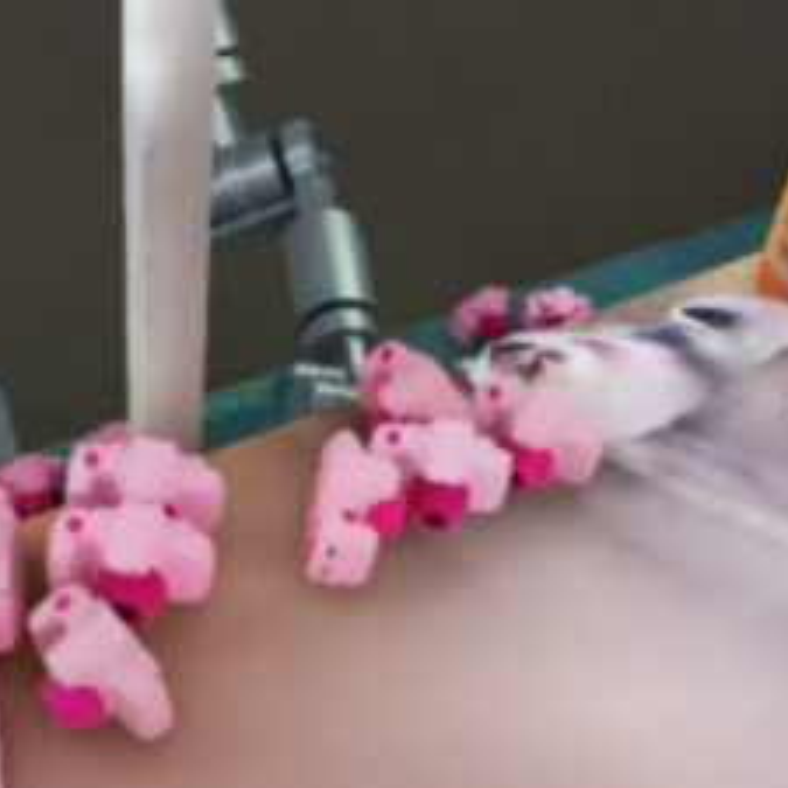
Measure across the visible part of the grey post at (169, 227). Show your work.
Actual size ≈ 4.0 cm
Edges: (126, 227), (209, 227)
Size in the image = 209 − 126 = 83 px
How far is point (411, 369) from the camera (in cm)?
76.6
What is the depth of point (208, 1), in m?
0.588
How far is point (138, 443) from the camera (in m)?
0.700
